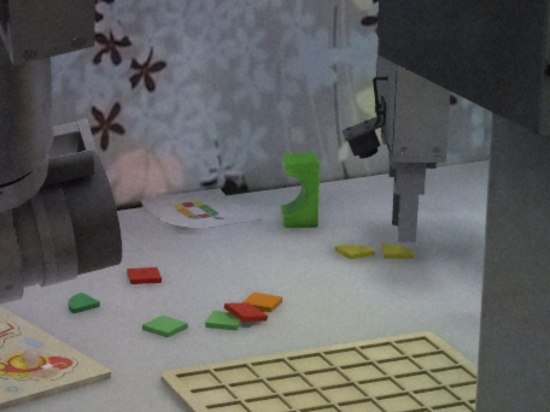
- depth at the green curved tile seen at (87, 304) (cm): 167
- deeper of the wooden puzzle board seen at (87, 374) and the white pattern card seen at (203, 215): white pattern card
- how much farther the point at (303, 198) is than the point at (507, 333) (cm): 63
